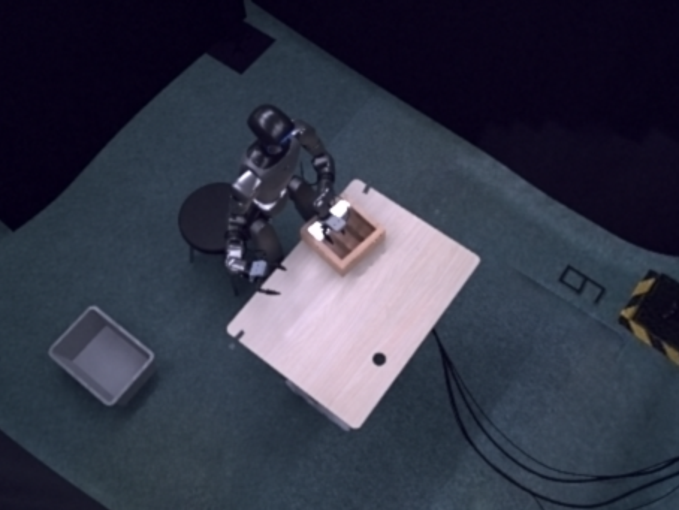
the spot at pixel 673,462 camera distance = 264 cm
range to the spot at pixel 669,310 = 292 cm
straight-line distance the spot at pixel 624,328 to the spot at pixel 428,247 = 115 cm
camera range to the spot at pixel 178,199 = 324 cm
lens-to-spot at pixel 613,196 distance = 275 cm
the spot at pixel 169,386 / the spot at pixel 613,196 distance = 214 cm
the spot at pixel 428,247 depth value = 240 cm
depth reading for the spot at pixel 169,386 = 283 cm
